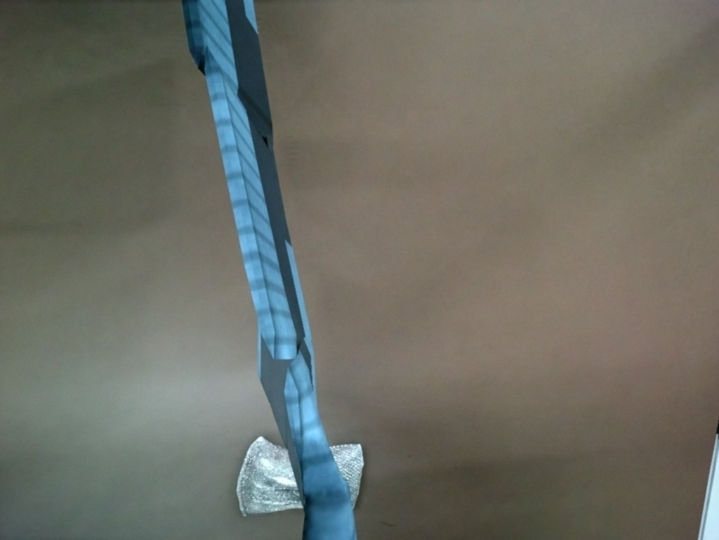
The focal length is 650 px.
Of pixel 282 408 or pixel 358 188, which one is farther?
pixel 358 188

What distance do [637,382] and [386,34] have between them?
454 millimetres

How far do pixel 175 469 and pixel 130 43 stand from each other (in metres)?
0.401

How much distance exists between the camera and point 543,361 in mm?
683

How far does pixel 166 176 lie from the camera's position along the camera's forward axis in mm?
566

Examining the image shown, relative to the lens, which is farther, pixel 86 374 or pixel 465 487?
pixel 465 487

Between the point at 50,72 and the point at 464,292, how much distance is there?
0.416m

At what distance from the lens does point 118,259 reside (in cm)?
57.9

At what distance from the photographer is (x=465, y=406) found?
0.683 metres

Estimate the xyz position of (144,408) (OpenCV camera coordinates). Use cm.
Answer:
(-20.6, 13.3, 62.5)

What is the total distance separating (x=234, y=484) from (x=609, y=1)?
584mm

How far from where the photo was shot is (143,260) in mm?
583

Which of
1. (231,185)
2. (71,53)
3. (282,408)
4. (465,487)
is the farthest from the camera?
(465,487)

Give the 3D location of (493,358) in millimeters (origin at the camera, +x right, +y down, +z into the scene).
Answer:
(139, 91, 672)

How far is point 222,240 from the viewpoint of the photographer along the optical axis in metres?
0.590

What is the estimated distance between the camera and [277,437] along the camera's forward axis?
65.7cm

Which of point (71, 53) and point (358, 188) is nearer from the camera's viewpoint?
point (71, 53)

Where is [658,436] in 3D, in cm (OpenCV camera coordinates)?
(33.9, 18.8, 73.6)

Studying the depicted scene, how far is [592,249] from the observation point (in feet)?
2.146

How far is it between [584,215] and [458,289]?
0.144 meters

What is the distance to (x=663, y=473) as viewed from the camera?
0.753 m

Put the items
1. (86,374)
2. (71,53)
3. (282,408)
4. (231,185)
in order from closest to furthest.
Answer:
(231,185)
(282,408)
(71,53)
(86,374)

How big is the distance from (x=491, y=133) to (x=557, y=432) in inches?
13.25
